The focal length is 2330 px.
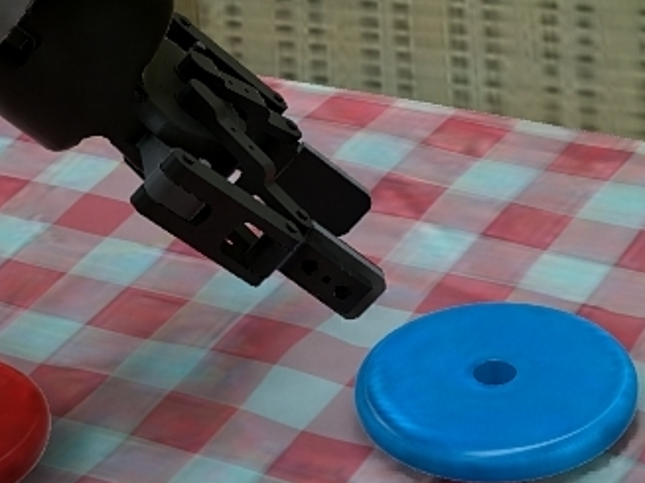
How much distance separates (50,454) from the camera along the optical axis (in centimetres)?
89.8

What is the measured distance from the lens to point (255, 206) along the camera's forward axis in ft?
2.670

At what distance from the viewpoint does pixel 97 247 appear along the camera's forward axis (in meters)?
1.030

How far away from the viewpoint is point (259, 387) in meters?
0.927

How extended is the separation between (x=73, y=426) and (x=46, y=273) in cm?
11.9

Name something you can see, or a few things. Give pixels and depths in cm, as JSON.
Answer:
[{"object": "blue disc", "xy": [482, 375], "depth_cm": 90.3}]

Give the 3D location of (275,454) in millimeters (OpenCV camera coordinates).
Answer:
(-18, 81, 887)

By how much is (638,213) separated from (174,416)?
23.6 cm

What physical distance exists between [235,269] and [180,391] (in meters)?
0.123

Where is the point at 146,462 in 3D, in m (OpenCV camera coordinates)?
(-0.067, 0.084, 0.888)

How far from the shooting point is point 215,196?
802 mm

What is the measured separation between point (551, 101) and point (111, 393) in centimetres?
56.0

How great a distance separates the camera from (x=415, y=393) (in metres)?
0.885

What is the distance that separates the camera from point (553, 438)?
0.854 meters

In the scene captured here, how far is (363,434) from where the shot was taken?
89.4cm
